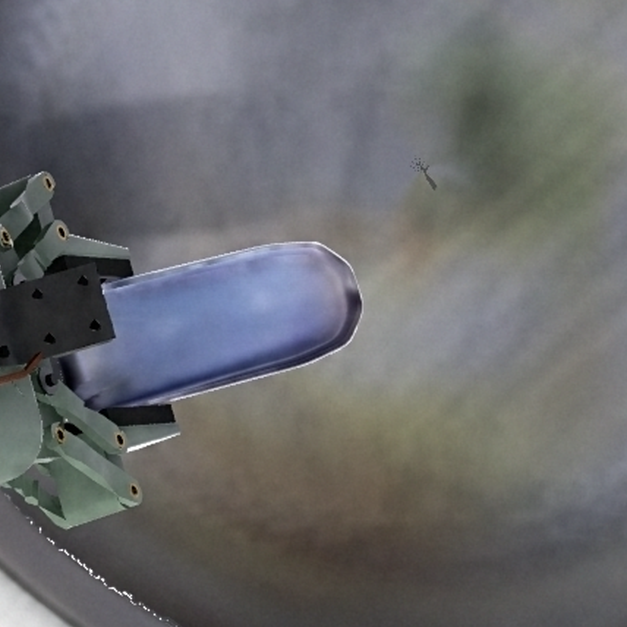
1. The surface at (59, 318) nearer to the lens than the surface at (201, 265)?
Yes.
2. how far apart the surface at (179, 299) and the surface at (90, 343)
Approximately 12.3 cm.
3. How far from the surface at (18, 434) is the surface at (201, 265)?
Approximately 14.7 cm.
4. How far away does the surface at (30, 539) sit from the point where this was shot?
Approximately 83.3 cm.
5. Which is at less depth: the surface at (179, 299) or the surface at (18, 434)?
The surface at (18, 434).
6. What's the z-distance of the surface at (101, 617) from the camera?
Approximately 81.9 cm.
